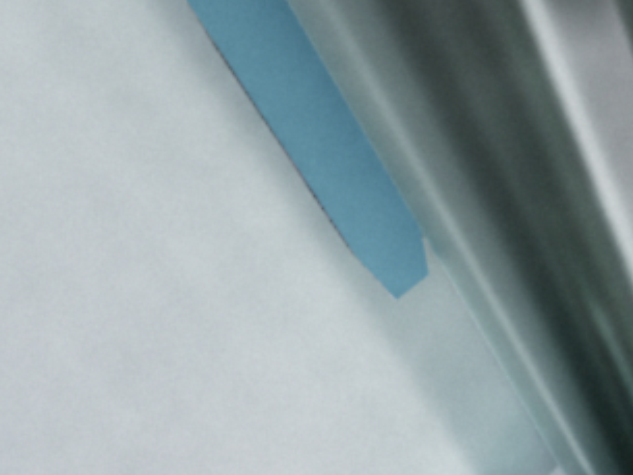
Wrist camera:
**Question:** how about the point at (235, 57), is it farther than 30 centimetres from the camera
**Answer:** No.

